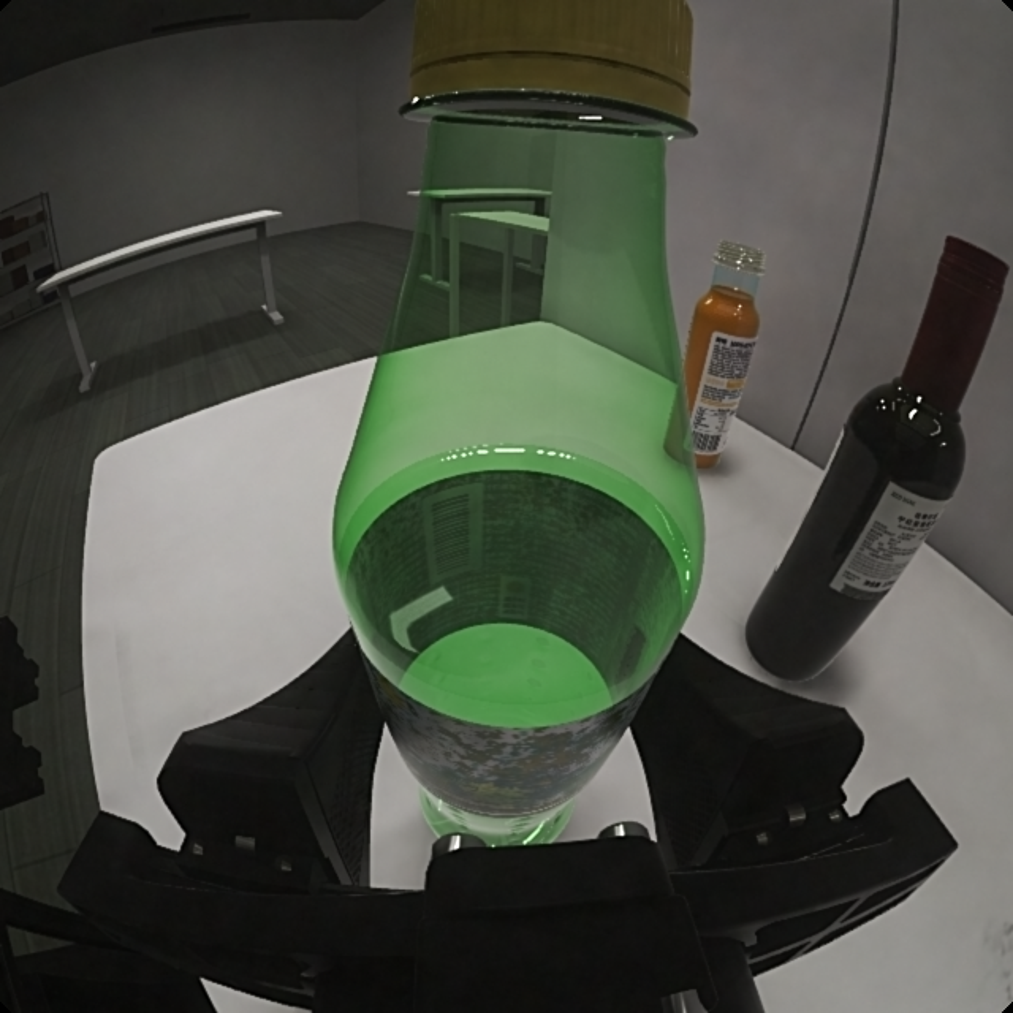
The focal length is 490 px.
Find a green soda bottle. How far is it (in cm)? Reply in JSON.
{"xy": [500, 576], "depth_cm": 5.1}
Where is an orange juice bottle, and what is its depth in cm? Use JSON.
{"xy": [706, 364], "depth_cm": 33.4}
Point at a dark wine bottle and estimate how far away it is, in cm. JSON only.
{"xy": [888, 488], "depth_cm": 15.3}
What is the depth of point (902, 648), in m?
0.246
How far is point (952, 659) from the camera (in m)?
0.234
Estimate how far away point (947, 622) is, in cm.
25.9
